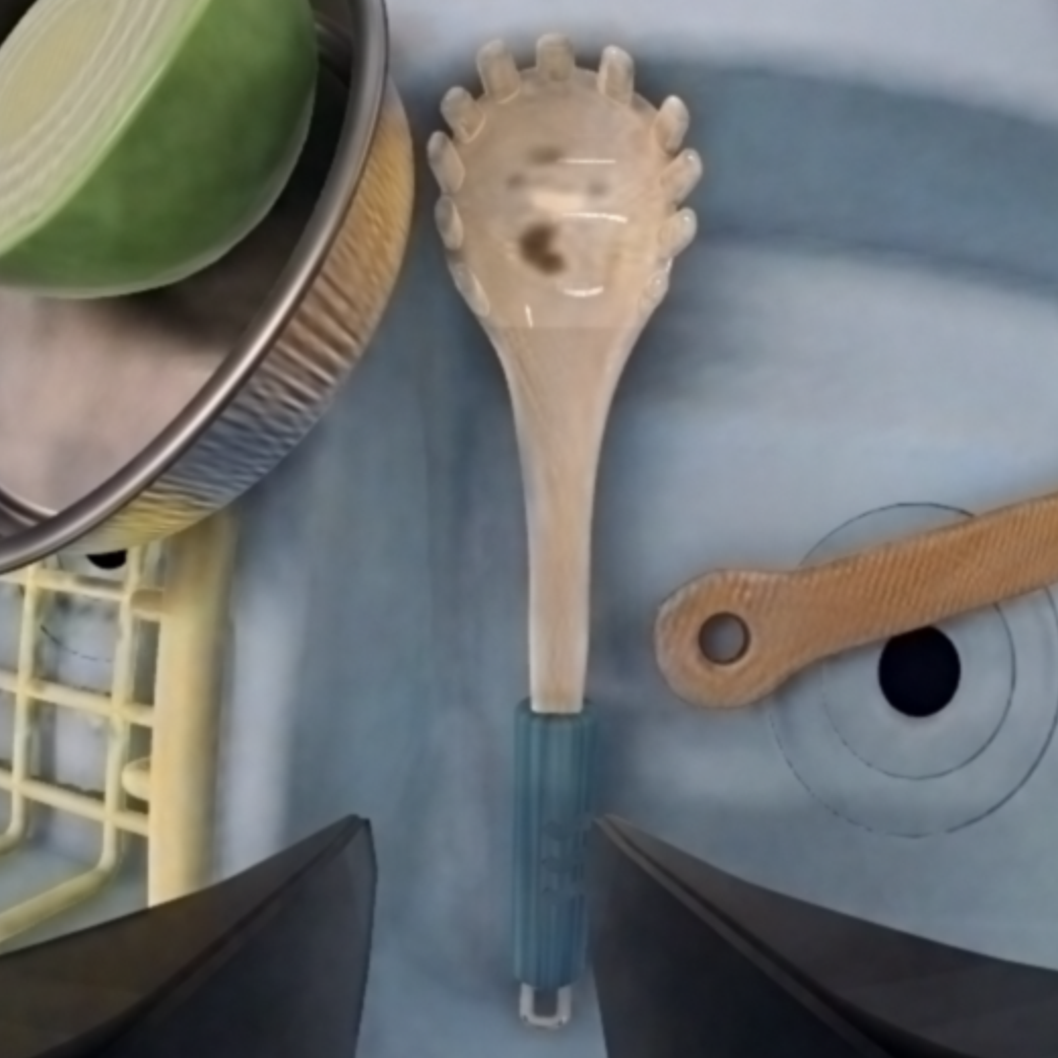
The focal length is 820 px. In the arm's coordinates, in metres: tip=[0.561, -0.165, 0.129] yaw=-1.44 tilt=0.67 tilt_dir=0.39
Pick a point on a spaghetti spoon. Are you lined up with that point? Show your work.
Spaghetti spoon: at (573, 246)
Spot straight below the gripper: (522, 780)
Error right in the picture ≈ 0.010 m
Error up in the picture ≈ 0.084 m
Picture right, in the arm's axes = (cos(yaw), sin(yaw)) = (cos(-1.44), sin(-1.44)) = (0.130, -0.991)
Picture up, in the arm's axes = (-sin(yaw), cos(yaw)) = (0.991, 0.130)
Move = error right × picture right + error up × picture up = 0.010 × (0.130, -0.991) + 0.084 × (0.991, 0.130) = (0.085, 0.001) m
Goal = tip + move = (0.561, -0.165) + (0.085, 0.001) = (0.646, -0.164) m
Distance to move = √(0.085² + 0.001²) = 0.085 m
Lined up (within 0.02 m)? 0.085 ≥ 0.02, so no
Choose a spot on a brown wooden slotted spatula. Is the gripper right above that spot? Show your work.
Brown wooden slotted spatula: at (862, 585)
Spot straight below the gripper: (522, 780)
Error right in the picture ≈ 0.061 m
Error up in the picture ≈ 0.032 m
Picture right, in the arm's axes = (cos(yaw), sin(yaw)) = (cos(-1.44), sin(-1.44)) = (0.130, -0.991)
Picture up, in the arm's axes = (-sin(yaw), cos(yaw)) = (0.991, 0.130)
Move = error right × picture right + error up × picture up = 0.061 × (0.130, -0.991) + 0.032 × (0.991, 0.130) = (0.040, -0.056) m
Goal = tip + move = (0.561, -0.165) + (0.040, -0.056) = (0.601, -0.221) m
Distance to move = √(0.040² + (-0.056)²) = 0.069 m
Lined up (within 0.02 m)? 0.069 ≥ 0.02, so no
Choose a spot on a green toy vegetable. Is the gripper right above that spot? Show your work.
Green toy vegetable: at (106, 137)
Spot straight below the gripper: (522, 780)
Error right in the picture ≈ -0.024 m
Error up in the picture ≈ 0.069 m
Picture right, in the arm's axes = (cos(yaw), sin(yaw)) = (cos(-1.44), sin(-1.44)) = (0.130, -0.991)
Picture up, in the arm's axes = (-sin(yaw), cos(yaw)) = (0.991, 0.130)
Move = error right × picture right + error up × picture up = -0.024 × (0.130, -0.991) + 0.069 × (0.991, 0.130) = (0.065, 0.033) m
Goal = tip + move = (0.561, -0.165) + (0.065, 0.033) = (0.626, -0.132) m
Distance to move = √(0.065² + 0.033²) = 0.073 m
Lined up (within 0.02 m)? 0.073 ≥ 0.02, so no
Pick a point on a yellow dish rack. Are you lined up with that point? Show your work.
Yellow dish rack: at (163, 784)
Spot straight below the gripper: (522, 780)
Error right in the picture ≈ -0.043 m
Error up in the picture ≈ 0.005 m
Picture right, in the arm's axes = (cos(yaw), sin(yaw)) = (cos(-1.44), sin(-1.44)) = (0.130, -0.991)
Picture up, in the arm's axes = (-sin(yaw), cos(yaw)) = (0.991, 0.130)
Move = error right × picture right + error up × picture up = -0.043 × (0.130, -0.991) + 0.005 × (0.991, 0.130) = (-0.001, 0.043) m
Goal = tip + move = (0.561, -0.165) + (-0.001, 0.043) = (0.560, -0.122) m
Distance to move = √((-0.001)² + 0.043²) = 0.043 m
Lined up (within 0.02 m)? 0.043 ≥ 0.02, so no
